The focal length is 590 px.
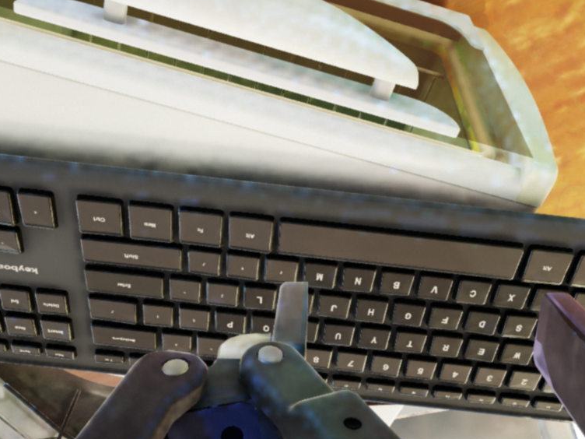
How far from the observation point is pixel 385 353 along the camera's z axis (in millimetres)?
323

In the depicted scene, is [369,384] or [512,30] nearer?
[369,384]

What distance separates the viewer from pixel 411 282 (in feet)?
0.957

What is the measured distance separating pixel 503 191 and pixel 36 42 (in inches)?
8.72

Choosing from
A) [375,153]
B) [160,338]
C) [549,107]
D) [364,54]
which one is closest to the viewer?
[364,54]

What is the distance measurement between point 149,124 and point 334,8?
9.8 centimetres

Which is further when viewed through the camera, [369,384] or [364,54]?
[369,384]

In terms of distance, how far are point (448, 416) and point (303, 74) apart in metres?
1.897

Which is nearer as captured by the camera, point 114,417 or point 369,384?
point 114,417

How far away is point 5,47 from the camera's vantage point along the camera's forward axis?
0.824 feet

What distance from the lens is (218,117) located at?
265 millimetres

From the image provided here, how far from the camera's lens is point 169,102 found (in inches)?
10.32

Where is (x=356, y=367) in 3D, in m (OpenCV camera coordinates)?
(0.035, 0.081, 0.327)

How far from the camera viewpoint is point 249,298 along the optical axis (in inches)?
11.96

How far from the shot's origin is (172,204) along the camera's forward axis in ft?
0.914

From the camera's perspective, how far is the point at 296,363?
115 millimetres

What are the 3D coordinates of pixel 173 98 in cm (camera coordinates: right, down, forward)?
(-5.3, -5.4, 26.1)

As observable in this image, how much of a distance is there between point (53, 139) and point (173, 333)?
11.8 cm

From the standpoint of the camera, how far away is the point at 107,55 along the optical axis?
25.6 cm

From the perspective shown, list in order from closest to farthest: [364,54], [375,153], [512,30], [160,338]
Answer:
[364,54] < [375,153] < [160,338] < [512,30]

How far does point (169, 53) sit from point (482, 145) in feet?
0.526

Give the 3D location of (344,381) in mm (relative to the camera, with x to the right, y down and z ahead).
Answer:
(29, 91, 334)

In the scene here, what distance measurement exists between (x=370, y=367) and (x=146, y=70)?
196mm
